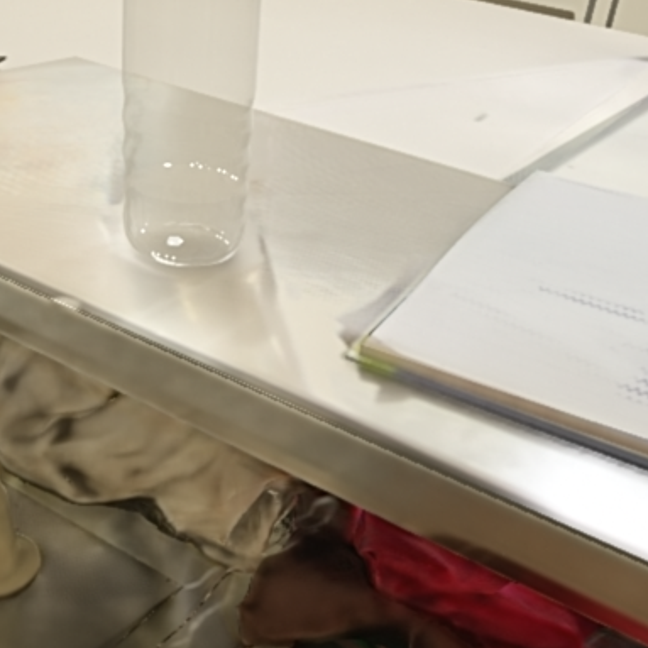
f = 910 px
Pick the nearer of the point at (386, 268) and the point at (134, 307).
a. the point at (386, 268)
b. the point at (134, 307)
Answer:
b
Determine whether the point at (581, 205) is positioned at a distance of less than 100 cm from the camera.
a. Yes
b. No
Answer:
a
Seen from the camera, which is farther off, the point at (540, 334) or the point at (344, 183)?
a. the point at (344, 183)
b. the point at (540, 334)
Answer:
a
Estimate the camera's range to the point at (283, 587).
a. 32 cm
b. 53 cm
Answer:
b
